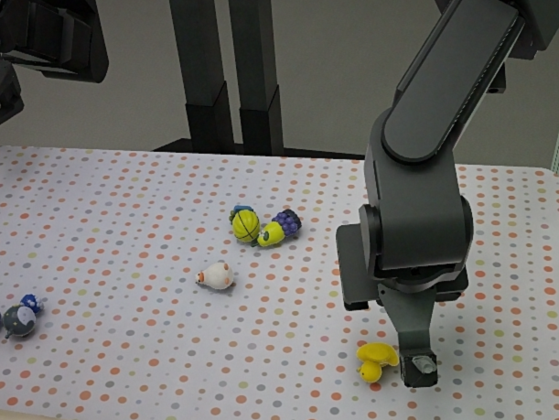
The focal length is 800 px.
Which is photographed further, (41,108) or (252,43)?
(41,108)

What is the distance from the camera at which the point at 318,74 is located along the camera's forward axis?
2447mm

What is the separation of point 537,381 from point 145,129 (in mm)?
1729

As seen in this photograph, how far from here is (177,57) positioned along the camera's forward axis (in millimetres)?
2569

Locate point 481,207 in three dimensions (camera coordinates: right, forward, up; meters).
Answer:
(0.229, 0.902, 0.003)

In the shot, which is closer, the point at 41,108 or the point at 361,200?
the point at 361,200

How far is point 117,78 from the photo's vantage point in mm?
2499

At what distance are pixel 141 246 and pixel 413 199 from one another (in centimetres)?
41.8

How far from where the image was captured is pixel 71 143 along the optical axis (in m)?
2.27

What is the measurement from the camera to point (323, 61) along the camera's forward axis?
2.50 meters

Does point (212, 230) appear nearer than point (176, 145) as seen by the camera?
Yes

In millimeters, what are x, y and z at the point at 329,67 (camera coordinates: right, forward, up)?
(155, 2473, 441)

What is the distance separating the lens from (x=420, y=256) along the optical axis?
558mm

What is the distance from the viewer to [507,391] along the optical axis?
0.72 meters

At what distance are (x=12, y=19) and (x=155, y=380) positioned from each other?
1.607 feet

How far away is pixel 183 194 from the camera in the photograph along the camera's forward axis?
94.9 cm

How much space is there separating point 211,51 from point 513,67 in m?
1.39
